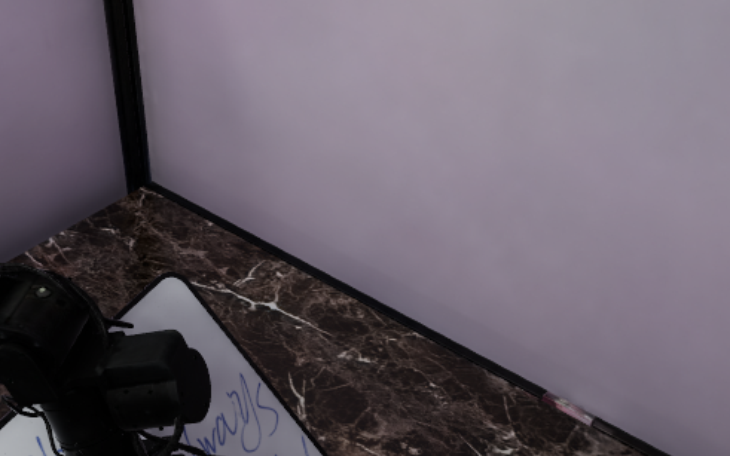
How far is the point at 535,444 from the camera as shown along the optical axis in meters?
1.106

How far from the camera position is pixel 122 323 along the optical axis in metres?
0.725

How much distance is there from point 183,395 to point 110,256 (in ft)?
2.346

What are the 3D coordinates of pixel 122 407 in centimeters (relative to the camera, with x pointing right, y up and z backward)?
(-18.0, -13.4, -68.8)

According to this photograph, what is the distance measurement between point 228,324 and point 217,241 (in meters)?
0.187

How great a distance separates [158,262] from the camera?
53.03 inches

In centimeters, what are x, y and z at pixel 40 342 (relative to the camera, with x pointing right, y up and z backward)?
(-22.8, -8.1, -65.1)

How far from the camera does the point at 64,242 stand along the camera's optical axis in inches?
54.06

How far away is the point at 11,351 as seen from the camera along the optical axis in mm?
649

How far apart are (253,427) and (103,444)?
0.268 meters

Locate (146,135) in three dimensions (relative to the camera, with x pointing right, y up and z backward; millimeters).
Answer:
(-356, 149, -1498)

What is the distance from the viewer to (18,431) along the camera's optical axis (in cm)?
79.6

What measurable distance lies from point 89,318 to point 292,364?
1.613ft

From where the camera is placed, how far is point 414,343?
123.5cm

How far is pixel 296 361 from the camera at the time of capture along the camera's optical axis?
119.7cm

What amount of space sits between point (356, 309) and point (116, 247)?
0.376 meters

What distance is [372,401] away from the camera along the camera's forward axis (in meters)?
1.148
